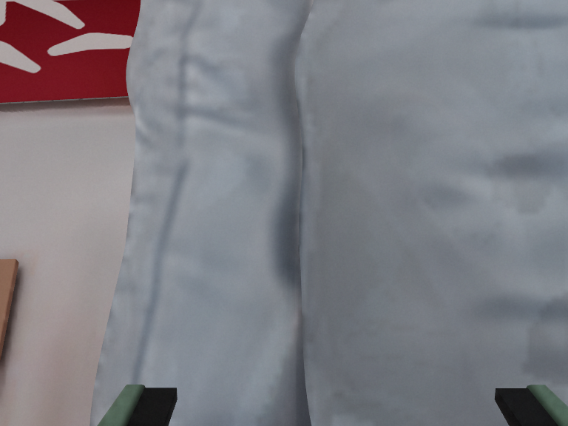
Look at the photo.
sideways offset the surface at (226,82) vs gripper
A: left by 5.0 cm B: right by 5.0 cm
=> A
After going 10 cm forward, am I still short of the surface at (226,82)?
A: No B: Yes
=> B
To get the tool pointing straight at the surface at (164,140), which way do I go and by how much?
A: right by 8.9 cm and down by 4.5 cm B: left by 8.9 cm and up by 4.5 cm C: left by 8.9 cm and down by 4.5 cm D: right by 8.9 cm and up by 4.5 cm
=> B
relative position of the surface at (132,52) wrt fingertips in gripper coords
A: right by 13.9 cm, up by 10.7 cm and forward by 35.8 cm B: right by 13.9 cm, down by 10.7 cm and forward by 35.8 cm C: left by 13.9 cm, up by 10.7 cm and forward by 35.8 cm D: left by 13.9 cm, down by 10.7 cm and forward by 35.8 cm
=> C
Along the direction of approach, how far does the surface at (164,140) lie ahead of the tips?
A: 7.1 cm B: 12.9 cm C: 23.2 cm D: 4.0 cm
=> C
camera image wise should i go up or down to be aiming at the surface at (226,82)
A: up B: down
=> A
